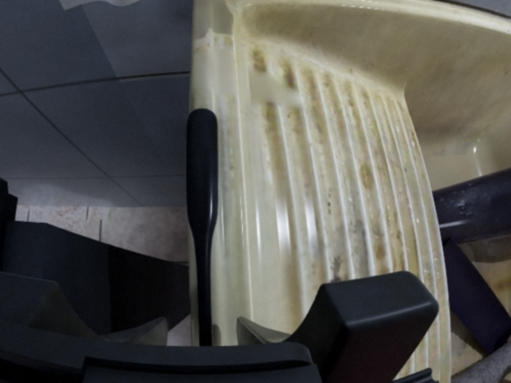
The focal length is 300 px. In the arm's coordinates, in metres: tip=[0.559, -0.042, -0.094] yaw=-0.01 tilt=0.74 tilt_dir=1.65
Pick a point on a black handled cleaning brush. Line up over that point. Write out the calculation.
Black handled cleaning brush: at (202, 162)
Going straight down, the gripper lands at: (202, 322)
Gap right in the picture ≈ 0.001 m
Gap up in the picture ≈ 0.091 m
Picture right, in the arm's axes = (cos(yaw), sin(yaw)) = (cos(-0.01), sin(-0.01)) = (1.000, -0.010)
Picture up, in the arm's axes = (-sin(yaw), cos(yaw)) = (0.010, 1.000)
Move = gap right × picture right + gap up × picture up = 0.001 × (1.000, -0.010) + 0.091 × (0.010, 1.000) = (0.002, 0.091) m
Goal = tip + move = (0.559, -0.042) + (0.002, 0.091) = (0.561, 0.049) m
Distance to move = √(0.002² + 0.091²) = 0.091 m
Already lined up (within 0.02 m)? 0.091 ≥ 0.02, so no
